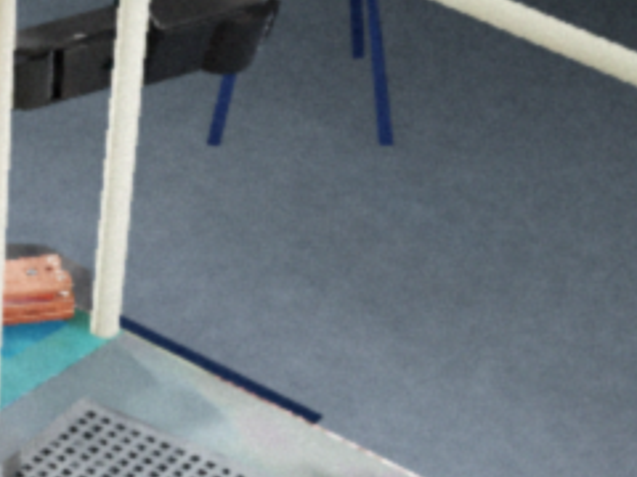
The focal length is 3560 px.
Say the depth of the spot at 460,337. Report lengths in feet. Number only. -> 17.3
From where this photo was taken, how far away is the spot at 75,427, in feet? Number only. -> 12.0
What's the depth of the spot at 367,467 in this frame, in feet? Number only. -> 12.1
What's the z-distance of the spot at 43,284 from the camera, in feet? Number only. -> 12.6
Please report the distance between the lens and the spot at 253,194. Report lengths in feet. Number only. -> 18.3
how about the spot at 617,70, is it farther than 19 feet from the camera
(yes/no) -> no
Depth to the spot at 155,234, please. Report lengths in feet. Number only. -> 17.9
